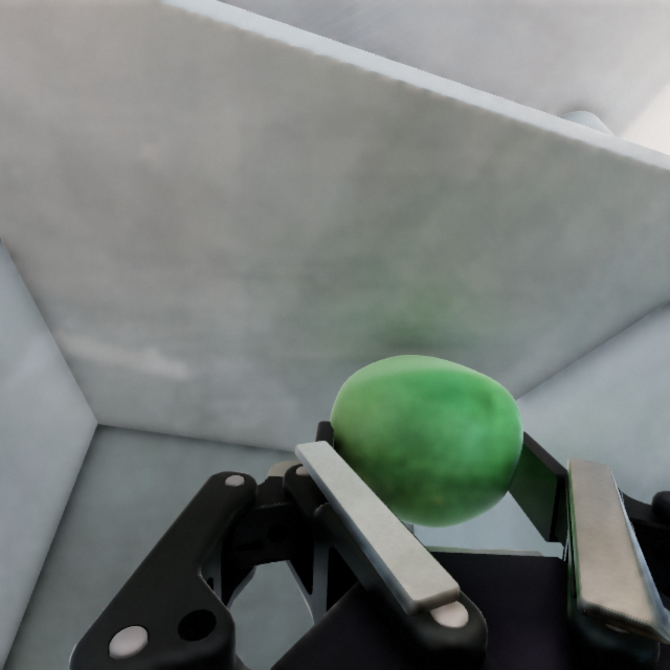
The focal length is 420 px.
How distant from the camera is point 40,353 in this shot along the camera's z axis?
19.5 cm

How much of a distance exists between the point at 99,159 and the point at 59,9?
3.7cm

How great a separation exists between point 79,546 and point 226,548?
0.214 meters

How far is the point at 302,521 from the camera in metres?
0.111

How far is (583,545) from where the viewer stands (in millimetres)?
78

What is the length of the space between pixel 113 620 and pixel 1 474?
15.7 cm

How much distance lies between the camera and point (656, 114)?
180 millimetres

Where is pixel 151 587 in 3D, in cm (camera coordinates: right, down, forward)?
(-3.3, 4.5, 7.5)

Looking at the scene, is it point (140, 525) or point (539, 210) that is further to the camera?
point (140, 525)

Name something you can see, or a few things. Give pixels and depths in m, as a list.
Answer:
- green toy food [458, 445]: 0.127 m

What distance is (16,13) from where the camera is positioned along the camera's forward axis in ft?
0.298

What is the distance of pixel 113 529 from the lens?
26.9cm

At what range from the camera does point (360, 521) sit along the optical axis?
0.084m

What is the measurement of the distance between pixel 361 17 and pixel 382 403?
14.2cm

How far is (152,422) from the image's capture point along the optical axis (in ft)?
0.951

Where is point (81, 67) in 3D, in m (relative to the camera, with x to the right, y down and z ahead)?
(-0.060, -0.063, 0.099)

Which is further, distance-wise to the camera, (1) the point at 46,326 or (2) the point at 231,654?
(1) the point at 46,326

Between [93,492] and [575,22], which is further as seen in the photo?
[93,492]
